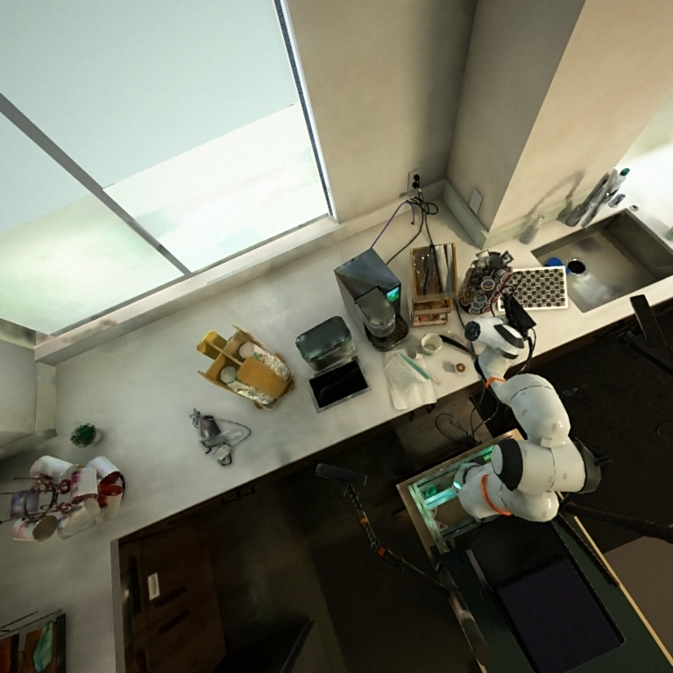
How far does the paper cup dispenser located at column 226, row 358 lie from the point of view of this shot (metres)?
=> 1.18 m
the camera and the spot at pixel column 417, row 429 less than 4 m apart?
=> Yes
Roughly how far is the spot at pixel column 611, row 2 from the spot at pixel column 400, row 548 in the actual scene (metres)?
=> 2.48 m
